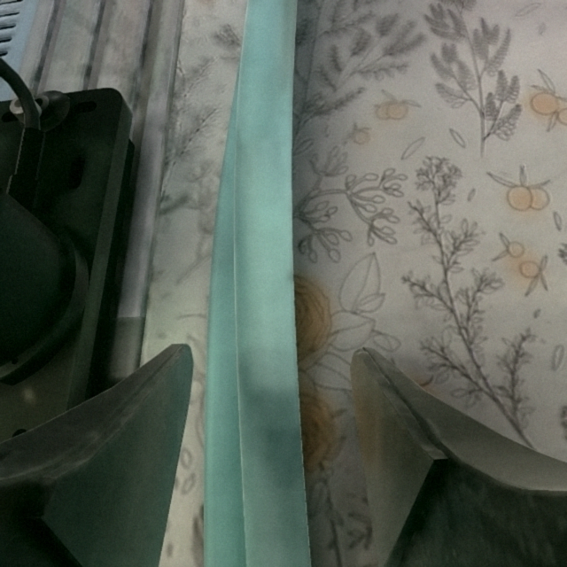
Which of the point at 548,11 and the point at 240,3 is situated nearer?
the point at 548,11

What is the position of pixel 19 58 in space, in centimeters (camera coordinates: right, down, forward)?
(-14.8, -12.6, 29.4)

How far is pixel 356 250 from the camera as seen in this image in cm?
20.7

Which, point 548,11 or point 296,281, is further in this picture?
point 548,11

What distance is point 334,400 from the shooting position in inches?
7.26

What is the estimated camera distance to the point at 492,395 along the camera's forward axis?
0.176 metres

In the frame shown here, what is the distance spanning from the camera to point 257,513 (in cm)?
14.9

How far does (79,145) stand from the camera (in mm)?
221

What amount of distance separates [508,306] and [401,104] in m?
0.102

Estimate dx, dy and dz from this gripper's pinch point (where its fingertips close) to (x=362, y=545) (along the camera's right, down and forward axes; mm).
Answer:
(28, 67, 23)

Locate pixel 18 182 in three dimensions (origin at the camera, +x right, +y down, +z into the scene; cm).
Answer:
(-10.1, -3.8, 19.9)

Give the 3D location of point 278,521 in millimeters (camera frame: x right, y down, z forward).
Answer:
(-1, 66, 146)

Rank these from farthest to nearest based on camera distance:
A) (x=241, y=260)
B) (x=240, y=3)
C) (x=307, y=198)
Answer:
1. (x=240, y=3)
2. (x=307, y=198)
3. (x=241, y=260)

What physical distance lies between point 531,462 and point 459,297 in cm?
12.5

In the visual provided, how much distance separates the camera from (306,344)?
19.5cm

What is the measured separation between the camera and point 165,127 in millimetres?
252

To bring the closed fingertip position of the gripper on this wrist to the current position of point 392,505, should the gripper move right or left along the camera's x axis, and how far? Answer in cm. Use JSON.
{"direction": "right", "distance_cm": 2.5}

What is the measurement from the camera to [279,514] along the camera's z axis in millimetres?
147

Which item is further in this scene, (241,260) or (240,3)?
(240,3)

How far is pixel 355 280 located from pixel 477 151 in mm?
76

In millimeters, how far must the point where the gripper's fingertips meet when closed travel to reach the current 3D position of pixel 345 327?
59

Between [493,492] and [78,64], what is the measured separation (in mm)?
291

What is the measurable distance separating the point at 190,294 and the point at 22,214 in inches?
2.68

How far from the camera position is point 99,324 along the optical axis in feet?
0.694

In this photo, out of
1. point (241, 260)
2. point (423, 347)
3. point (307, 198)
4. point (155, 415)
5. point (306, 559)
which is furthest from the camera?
point (307, 198)

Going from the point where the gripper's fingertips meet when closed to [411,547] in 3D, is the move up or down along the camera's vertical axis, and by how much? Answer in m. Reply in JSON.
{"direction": "down", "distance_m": 0.035}
